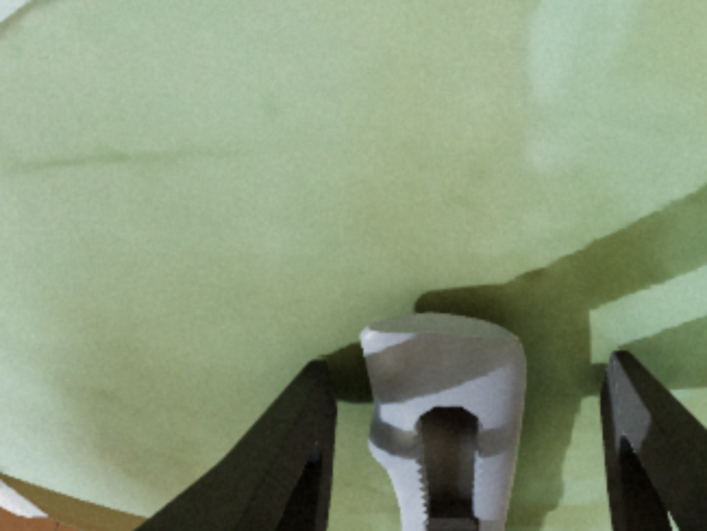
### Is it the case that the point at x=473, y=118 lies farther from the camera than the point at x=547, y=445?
Nope

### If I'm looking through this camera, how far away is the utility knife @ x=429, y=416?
Approx. 10.2 cm

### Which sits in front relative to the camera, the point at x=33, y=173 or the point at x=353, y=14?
The point at x=353, y=14

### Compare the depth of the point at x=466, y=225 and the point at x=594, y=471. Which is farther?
The point at x=594, y=471

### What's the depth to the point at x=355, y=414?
Approx. 11.6 cm

